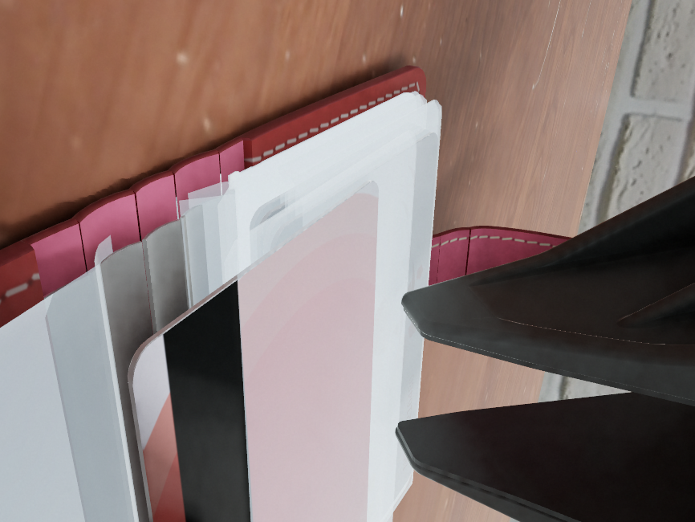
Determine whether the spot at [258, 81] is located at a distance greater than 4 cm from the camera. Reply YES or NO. YES
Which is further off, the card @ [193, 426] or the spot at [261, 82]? The spot at [261, 82] is further.
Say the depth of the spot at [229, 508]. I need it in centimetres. Its depth is about 8.9 cm.
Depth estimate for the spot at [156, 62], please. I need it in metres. Roughly 0.078 m.
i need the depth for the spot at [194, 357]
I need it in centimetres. That's 7.4 cm.
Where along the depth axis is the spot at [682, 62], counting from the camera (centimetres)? 52.5 cm.
